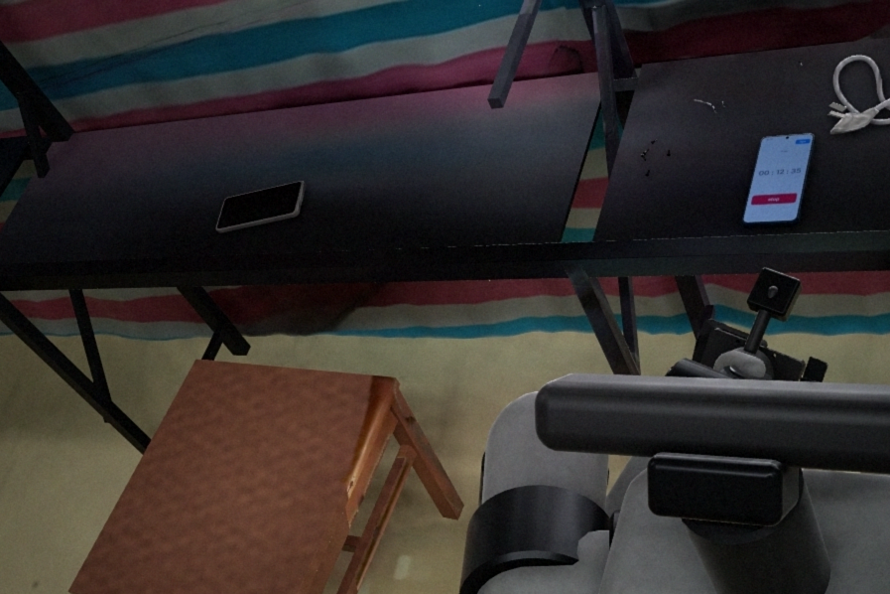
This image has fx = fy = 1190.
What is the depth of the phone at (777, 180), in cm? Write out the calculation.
Actual size ≈ 7.9 cm
Edge pixels: (752, 175), (806, 186)
Size in the image = √((806 − 752)² + (186 − 175)²) = 55 px
Depth = focal length × actual size / size in the image = 1190 × 7.9 / 55 = 170.9 cm
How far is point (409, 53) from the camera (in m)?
1.979
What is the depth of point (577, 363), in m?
2.510
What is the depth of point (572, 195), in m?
1.751
